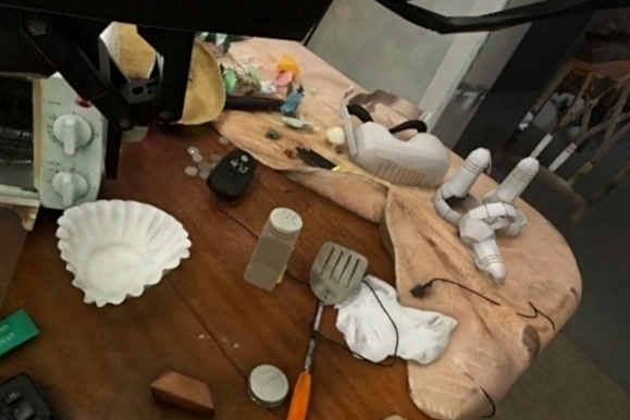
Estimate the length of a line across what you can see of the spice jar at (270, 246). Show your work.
Physical span ≈ 4.2 cm
Edge pixels: (257, 241), (290, 254)
Span in the image = √((290 − 257)² + (254 − 241)²) = 35 px
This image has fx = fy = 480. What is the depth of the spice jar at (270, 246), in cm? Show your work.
Distance from the camera = focal length × physical span ÷ span in the image = 480 × 4.2 ÷ 35 = 57.6 cm
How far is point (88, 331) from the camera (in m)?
0.507
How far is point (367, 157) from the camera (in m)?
0.857
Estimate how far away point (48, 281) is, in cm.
53.9
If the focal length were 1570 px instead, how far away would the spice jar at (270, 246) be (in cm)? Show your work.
Distance from the camera = focal length × physical span ÷ span in the image = 1570 × 4.2 ÷ 35 = 188.4 cm
